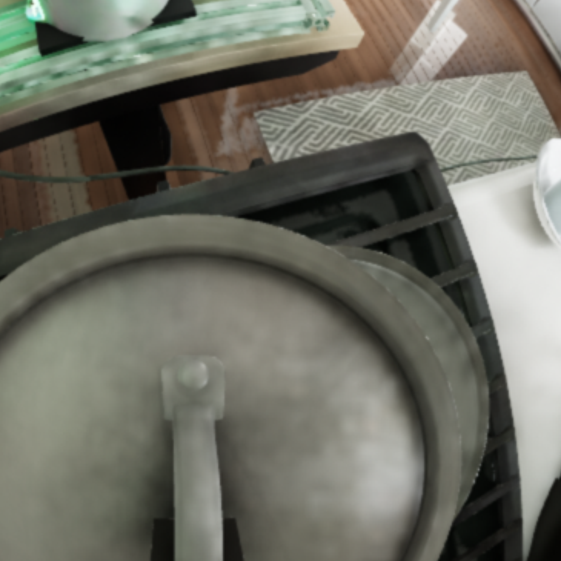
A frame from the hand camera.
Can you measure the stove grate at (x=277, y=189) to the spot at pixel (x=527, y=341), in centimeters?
about 30.0 cm
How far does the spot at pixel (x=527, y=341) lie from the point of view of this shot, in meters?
about 0.386 m
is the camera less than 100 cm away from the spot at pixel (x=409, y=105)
no
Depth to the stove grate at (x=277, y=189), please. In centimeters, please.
about 31.1 cm
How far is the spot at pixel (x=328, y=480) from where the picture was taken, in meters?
about 0.123 m
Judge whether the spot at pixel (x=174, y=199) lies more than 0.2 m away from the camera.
yes
